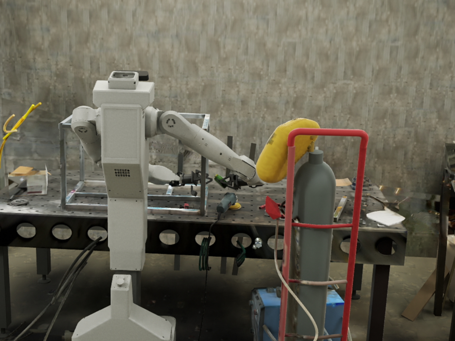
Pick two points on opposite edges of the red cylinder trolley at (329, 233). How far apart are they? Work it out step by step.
Real span ≈ 35.5 cm
Edge pixels: (284, 228), (357, 236)
Apparent span = sqrt((357 - 284)^2 + (236 - 228)^2) = 73 px
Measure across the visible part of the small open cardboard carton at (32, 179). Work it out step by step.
Real span ≈ 22.4 cm
Edge pixels: (8, 181), (47, 179)
Apparent span = sqrt((47 - 8)^2 + (181 - 179)^2) = 39 px
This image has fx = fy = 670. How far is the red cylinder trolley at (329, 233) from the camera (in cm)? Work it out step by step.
Depth = focal length * real span / apparent span = 670 * 35.5 / 73 = 325.8 cm
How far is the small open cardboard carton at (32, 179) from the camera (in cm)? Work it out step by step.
Depth = focal length * real span / apparent span = 670 * 22.4 / 39 = 384.8 cm
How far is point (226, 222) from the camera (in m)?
3.678
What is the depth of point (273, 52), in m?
5.167
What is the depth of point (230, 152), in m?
3.309
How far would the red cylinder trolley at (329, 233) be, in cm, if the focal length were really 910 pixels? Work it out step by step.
Depth = focal length * real span / apparent span = 910 * 35.5 / 73 = 442.5 cm
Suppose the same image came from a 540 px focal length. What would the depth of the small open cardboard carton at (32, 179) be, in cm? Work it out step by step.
Depth = focal length * real span / apparent span = 540 * 22.4 / 39 = 310.2 cm
